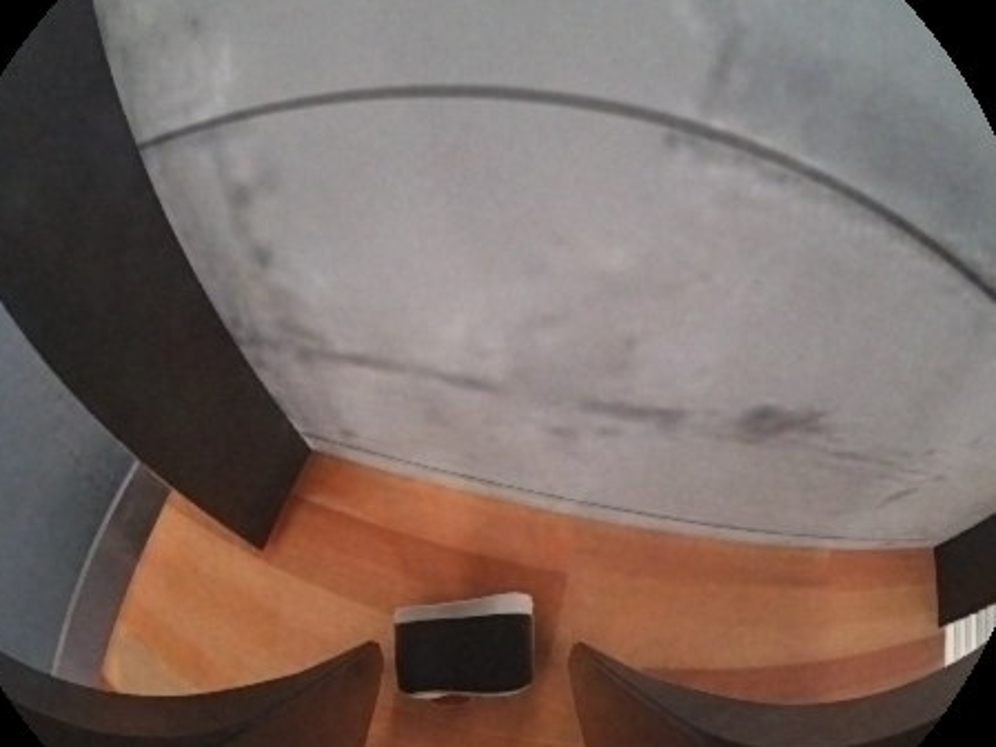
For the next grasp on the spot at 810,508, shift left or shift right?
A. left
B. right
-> B. right
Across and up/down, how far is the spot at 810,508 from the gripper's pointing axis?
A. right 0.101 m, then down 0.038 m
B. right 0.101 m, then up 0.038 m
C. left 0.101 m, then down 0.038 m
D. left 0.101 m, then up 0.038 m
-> B. right 0.101 m, then up 0.038 m
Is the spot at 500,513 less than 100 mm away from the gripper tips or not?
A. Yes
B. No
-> A. Yes
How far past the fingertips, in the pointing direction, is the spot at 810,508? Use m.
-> 0.006 m
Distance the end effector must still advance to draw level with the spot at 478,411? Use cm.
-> 1.9 cm
